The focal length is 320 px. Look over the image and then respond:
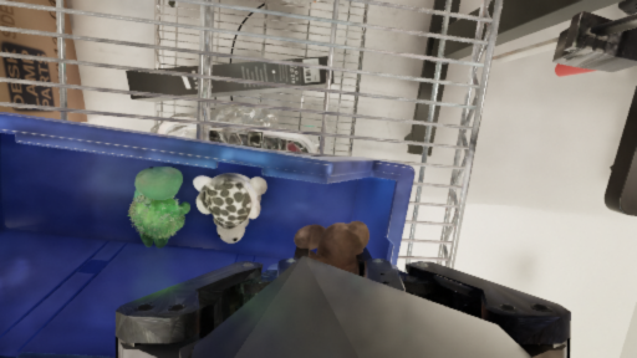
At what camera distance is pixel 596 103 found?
1.081 m

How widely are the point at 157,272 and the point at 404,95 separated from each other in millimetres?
923

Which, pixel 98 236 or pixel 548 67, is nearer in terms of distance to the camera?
pixel 98 236

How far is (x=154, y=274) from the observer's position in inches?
10.29

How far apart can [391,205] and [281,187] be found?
11.0 cm

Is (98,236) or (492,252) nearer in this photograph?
(98,236)

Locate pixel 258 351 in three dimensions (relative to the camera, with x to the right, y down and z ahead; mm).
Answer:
(-8, 23, 43)

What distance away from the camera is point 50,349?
0.592 ft

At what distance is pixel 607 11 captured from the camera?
3.370ft

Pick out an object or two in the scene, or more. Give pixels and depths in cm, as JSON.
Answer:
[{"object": "green toy", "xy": [159, 182], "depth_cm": 25.7}]

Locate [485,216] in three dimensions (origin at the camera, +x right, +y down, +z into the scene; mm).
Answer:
(591, 134, 1119)

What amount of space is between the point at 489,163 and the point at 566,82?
36.3 centimetres

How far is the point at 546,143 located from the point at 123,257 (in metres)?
1.270

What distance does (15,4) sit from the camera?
0.255 m

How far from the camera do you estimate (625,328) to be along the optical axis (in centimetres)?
126.7

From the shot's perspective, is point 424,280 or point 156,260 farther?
point 156,260

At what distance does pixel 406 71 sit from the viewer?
100.1 centimetres

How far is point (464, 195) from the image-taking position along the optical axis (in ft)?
1.057
